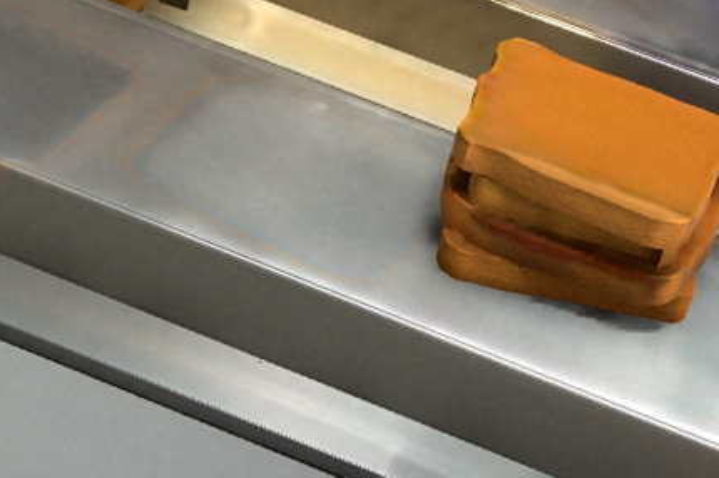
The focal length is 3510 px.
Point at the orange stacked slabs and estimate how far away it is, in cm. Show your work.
Position in the image: (664, 147)
Endpoints: (471, 96), (711, 193)
Size in pixels = sqrt((711 - 471)^2 + (193 - 96)^2) = 259 px
Physical size: about 8.9 cm
Depth = focal length * physical size / size in pixels = 3510 * 8.9 / 259 = 120.6 cm
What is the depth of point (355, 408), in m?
1.215
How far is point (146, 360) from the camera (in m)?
1.216
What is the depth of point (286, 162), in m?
1.260
